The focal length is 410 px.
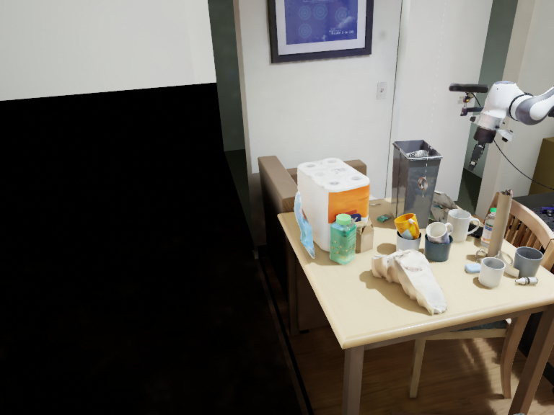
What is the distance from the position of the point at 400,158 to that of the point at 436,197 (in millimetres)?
258

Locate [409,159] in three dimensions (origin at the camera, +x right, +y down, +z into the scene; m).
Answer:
(0.547, -0.198, 1.688)

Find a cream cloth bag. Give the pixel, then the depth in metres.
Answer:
(418, 273), 1.398 metres

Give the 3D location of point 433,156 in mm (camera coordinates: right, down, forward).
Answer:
(648, -210, 1687)

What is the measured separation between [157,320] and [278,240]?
94.4cm

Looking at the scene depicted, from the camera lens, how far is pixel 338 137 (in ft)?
9.12

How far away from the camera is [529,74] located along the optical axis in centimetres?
288.4

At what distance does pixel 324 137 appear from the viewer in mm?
2759

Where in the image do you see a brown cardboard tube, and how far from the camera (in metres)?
[498,235], 1.565 metres

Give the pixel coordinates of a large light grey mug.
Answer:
[464, 217]

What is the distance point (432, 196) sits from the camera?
70.05 inches

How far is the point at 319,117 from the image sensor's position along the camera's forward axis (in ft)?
8.82

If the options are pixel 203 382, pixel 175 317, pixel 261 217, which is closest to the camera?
pixel 203 382

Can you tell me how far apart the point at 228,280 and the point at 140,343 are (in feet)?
2.40

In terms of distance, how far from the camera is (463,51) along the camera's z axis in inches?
122.61

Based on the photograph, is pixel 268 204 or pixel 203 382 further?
pixel 268 204

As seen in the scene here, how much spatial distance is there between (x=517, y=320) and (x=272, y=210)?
1.32 meters

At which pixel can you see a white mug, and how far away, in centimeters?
(433, 233), 166.0 centimeters

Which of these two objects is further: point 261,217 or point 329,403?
point 261,217

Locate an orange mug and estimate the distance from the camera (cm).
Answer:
(408,230), 162.5 cm

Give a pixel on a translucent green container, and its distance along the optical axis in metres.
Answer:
(341, 244), 1.605 metres

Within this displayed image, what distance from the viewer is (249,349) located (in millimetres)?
2322

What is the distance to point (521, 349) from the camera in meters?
2.09
